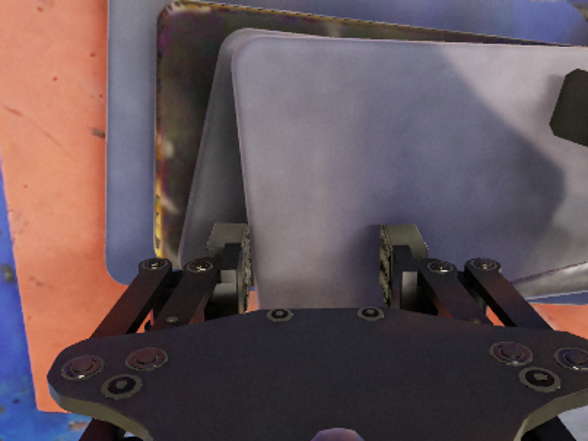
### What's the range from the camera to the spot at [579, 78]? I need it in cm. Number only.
17.5

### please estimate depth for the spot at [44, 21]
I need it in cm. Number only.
19.1

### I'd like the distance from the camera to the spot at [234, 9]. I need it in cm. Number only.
18.3

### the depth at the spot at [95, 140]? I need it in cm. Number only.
20.6

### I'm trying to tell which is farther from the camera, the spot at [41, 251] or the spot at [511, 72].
spot at [41, 251]

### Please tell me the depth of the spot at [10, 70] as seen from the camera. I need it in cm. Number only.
19.3

